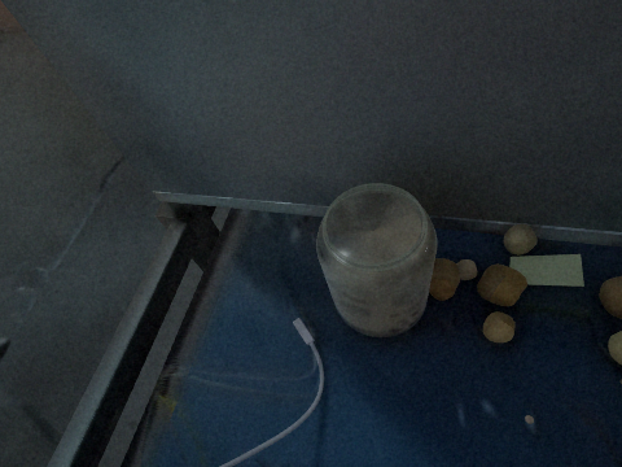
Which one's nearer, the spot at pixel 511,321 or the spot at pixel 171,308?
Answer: the spot at pixel 511,321
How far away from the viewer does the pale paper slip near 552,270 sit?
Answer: 0.35 meters
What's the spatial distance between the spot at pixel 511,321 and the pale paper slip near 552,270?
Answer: 0.08 meters
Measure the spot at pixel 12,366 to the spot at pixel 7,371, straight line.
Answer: 0.02 meters
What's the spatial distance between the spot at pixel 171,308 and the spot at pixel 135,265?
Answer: 0.28 meters
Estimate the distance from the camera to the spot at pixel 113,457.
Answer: 1.10 meters
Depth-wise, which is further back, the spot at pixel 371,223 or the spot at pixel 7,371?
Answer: the spot at pixel 7,371
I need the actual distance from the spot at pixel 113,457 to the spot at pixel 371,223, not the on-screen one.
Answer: 1.23 meters
